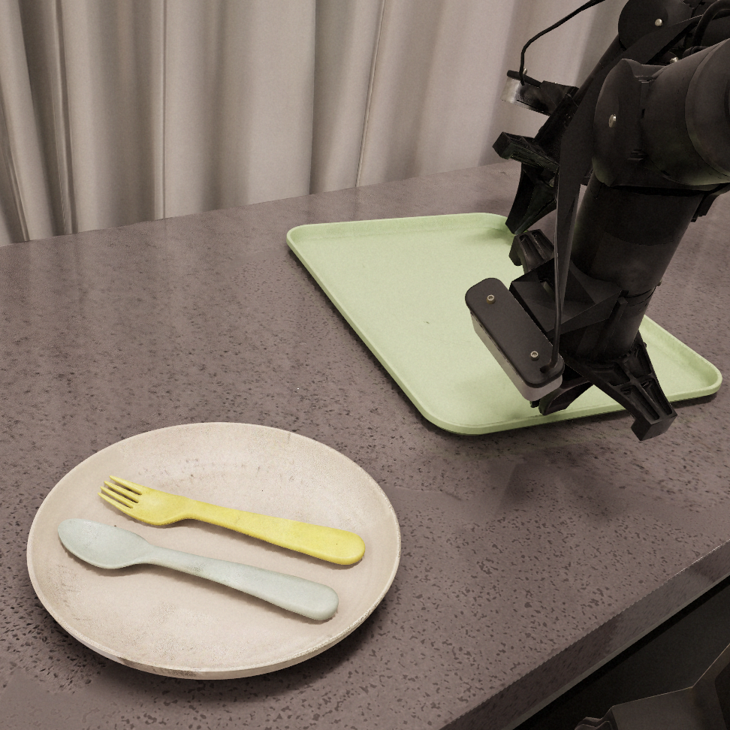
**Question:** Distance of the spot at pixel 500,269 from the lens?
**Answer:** 87.7 cm

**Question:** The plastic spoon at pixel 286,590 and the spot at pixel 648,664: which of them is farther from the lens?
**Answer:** The spot at pixel 648,664

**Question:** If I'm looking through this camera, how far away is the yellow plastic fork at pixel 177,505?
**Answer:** 51.0 cm

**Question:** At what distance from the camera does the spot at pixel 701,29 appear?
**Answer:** 39.2 cm

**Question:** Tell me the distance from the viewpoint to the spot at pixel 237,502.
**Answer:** 52.8 cm

